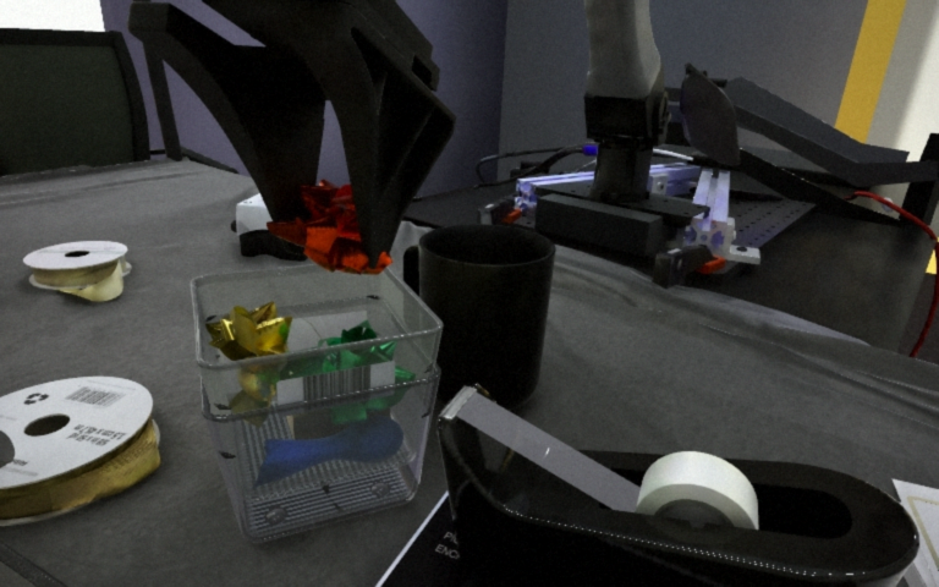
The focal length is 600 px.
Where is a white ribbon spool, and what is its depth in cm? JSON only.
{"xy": [84, 267], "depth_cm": 52.9}
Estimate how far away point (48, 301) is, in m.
0.496
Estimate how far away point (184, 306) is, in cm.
50.7
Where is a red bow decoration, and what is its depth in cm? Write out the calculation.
Pixel: (327, 230)
Edges: (302, 200), (381, 271)
Size in pixels = sqrt((381 - 302)^2 + (271 - 200)^2) = 106 px
True size: about 5.1 cm
Distance from the camera = focal length * true size / size in pixels = 600 * 5.1 / 106 = 28.9 cm
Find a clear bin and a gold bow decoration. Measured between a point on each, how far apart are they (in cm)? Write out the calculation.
Clear bin: at (345, 459), depth: about 26.4 cm
Gold bow decoration: at (237, 334), depth: about 26.8 cm
Gap in the image plane: about 7.4 cm
Depth gap = 26.8 - 26.4 = 0.4 cm
Total distance = sqrt(gap in the image plane^2 + depth gap^2) = sqrt(7.4^2 + 0.4^2) = 7.4 cm
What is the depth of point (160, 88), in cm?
101.9
